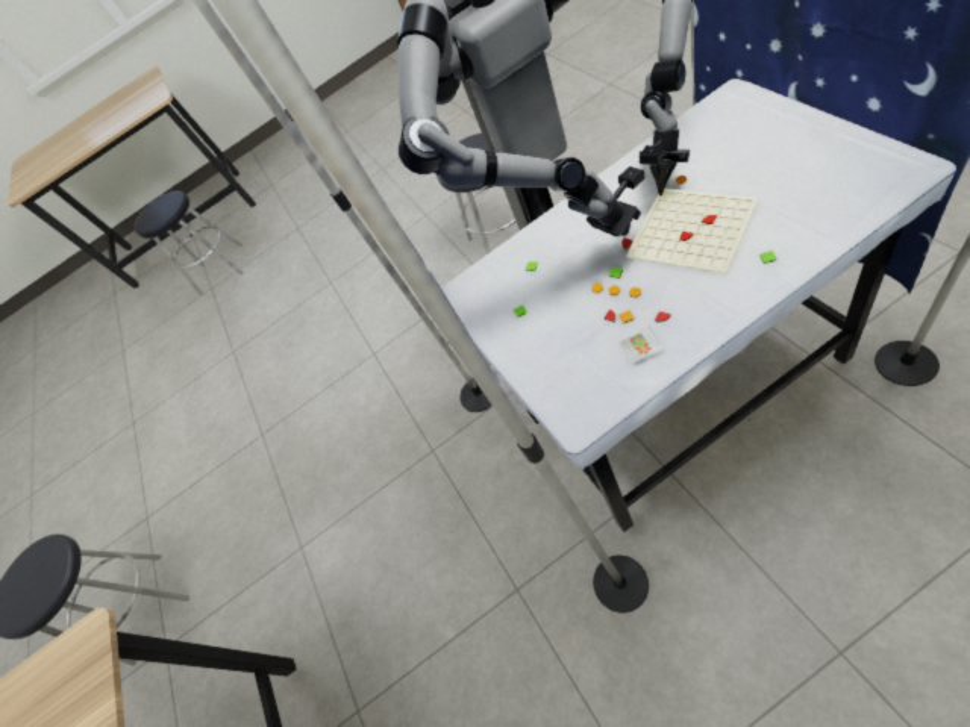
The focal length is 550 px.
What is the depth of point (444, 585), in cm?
176.5
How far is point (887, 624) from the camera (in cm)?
134.5
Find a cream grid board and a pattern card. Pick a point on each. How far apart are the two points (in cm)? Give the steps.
Cream grid board: pixel (663, 238), depth ≈ 125.0 cm
Pattern card: pixel (634, 347), depth ≈ 113.0 cm
Difference in the image plane ≈ 27.2 cm
Depth difference = 125.0 − 113.0 = 12.0 cm
Straight-line distance = √(difference in the image plane² + depth difference²) = √(27.2² + 12.0²) = 29.7 cm
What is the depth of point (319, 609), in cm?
186.6
